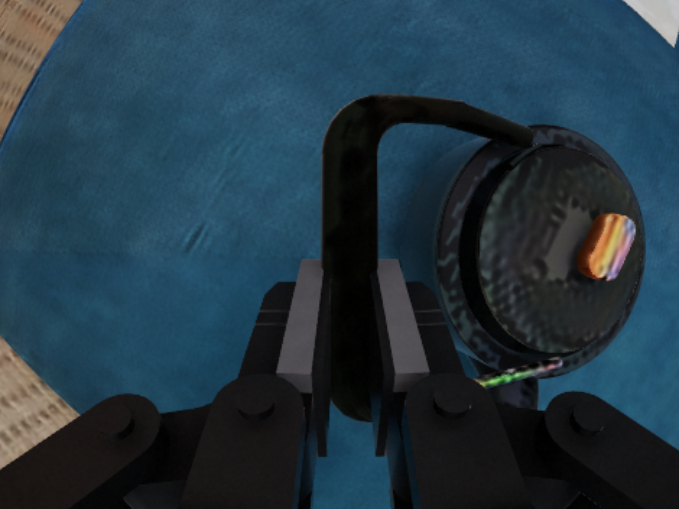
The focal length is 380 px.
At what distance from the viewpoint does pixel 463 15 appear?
151mm

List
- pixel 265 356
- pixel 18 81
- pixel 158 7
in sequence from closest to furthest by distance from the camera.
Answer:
pixel 265 356, pixel 158 7, pixel 18 81

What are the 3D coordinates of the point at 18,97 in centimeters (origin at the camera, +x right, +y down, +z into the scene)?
(-48.1, -23.4, 39.7)

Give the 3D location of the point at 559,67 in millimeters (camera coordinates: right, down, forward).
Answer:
(108, -93, 152)

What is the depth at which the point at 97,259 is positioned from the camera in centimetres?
16.0

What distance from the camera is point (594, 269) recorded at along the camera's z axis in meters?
0.092

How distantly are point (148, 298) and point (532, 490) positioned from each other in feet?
0.544

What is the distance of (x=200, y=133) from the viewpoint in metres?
0.156

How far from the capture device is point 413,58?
0.153m

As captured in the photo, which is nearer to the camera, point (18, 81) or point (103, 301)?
point (103, 301)

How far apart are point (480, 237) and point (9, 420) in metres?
0.335

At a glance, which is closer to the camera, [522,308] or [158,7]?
[522,308]

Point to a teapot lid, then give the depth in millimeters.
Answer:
(542, 263), 100 millimeters

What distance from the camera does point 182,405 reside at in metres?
0.163

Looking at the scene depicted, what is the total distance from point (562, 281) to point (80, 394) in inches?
8.88

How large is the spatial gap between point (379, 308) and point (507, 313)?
55 mm

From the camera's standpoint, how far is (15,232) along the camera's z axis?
0.523ft

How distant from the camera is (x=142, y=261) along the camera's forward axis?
0.159 meters
